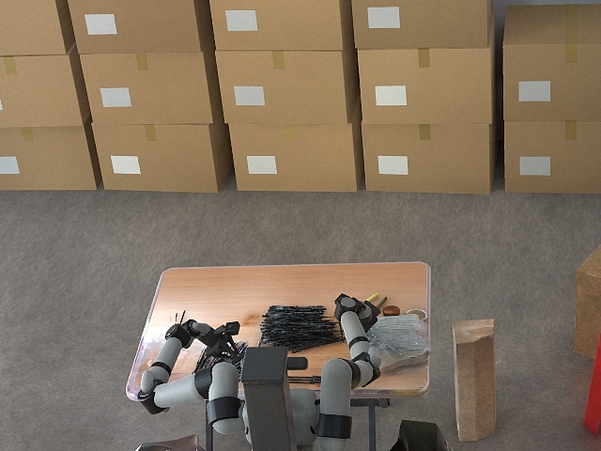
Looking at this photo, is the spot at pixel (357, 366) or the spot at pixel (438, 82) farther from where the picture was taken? spot at pixel (438, 82)
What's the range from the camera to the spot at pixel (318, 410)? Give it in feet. 11.6
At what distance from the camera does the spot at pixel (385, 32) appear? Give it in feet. 19.1
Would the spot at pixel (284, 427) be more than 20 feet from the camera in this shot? No
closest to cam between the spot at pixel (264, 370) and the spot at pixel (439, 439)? spot at pixel (264, 370)
